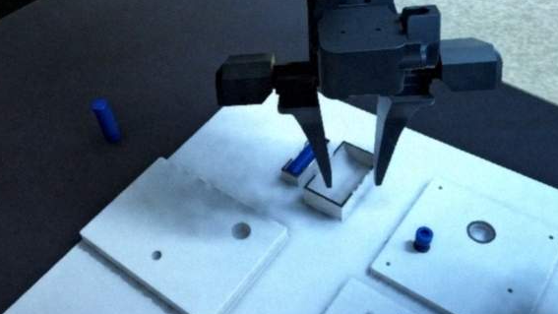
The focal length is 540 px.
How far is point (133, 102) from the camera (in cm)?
61.2
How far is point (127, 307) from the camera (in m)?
0.44
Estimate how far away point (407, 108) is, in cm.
36.5
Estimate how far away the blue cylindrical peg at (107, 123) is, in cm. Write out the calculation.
Actual span ~ 5.0 cm
Edges: (97, 99), (115, 142)
Apparent span = sqrt((115 - 97)**2 + (142 - 99)**2) = 47 px
Distance = focal length * actual span / apparent span = 540 * 5.0 / 47 = 57.4 cm
